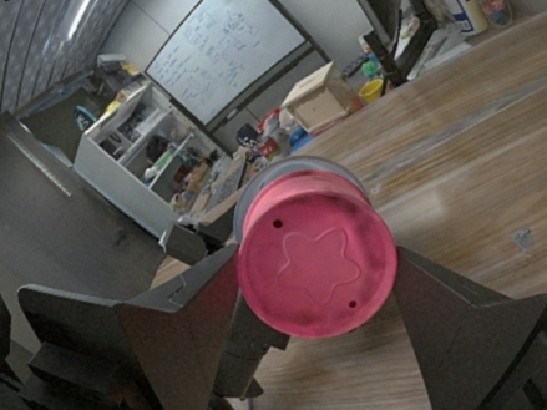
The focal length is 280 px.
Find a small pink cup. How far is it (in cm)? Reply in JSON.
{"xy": [300, 217], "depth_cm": 10.0}
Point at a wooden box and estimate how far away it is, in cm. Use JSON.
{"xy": [322, 100], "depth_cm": 67.8}
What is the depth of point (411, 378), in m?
0.207
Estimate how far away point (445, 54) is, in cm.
54.0
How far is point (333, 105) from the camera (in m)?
0.678
